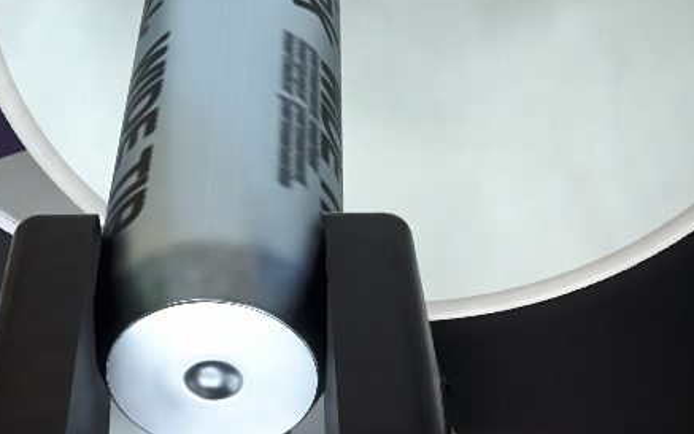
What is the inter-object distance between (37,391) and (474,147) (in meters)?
0.101

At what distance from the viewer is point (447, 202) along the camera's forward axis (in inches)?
7.07

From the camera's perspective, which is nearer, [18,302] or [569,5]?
[18,302]

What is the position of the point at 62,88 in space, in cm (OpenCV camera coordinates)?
(-3.2, -1.4, 15.9)

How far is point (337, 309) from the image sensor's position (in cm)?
10.2

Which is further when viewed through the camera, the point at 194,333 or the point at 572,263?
the point at 572,263

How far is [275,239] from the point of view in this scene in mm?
108

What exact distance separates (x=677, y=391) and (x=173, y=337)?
5.144ft

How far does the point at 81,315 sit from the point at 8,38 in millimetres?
57

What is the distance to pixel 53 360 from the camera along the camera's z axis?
9.6cm

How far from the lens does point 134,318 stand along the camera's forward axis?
0.346 ft

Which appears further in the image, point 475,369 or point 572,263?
point 475,369

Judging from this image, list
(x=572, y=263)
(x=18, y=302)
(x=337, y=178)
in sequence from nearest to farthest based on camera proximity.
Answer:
(x=18, y=302) → (x=337, y=178) → (x=572, y=263)

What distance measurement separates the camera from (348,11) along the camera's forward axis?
20.5 centimetres

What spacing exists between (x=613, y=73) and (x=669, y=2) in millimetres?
11

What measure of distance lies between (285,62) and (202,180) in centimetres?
2.0

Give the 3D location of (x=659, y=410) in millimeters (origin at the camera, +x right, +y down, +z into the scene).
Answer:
(351, 218, 1637)

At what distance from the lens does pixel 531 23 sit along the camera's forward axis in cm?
19.6

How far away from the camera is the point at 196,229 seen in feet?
0.352

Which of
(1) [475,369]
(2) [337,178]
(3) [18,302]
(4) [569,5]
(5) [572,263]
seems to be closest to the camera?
(3) [18,302]

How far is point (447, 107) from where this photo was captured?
0.627 ft

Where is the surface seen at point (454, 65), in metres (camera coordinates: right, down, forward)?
(0.015, -0.020, 0.196)

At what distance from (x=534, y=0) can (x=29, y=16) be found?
0.075 metres
